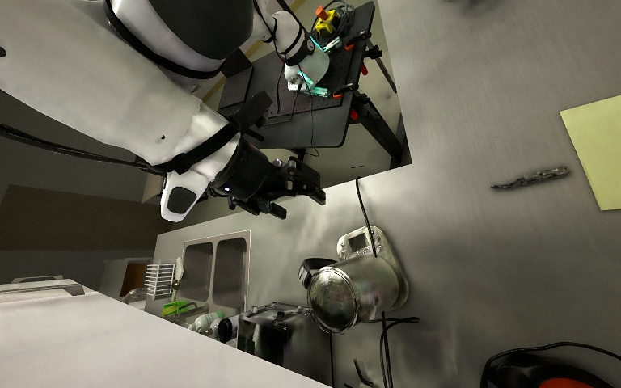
How far is the spot at column 274, row 331 to the white flat panel located at column 80, row 312?
A) 15.6 inches
B) 8.3 inches
C) 4.4 inches
A
Distance of the spot at column 431, row 165 relative to the steel kettle located at column 357, row 301?
A) 16.5 inches
B) 7.6 inches
A
Please estimate how far the spot at column 559, row 115 lies from the spot at column 346, row 9.
A) 31.4 inches
B) 18.4 inches
C) 10.8 inches
D) 53.4 inches
A
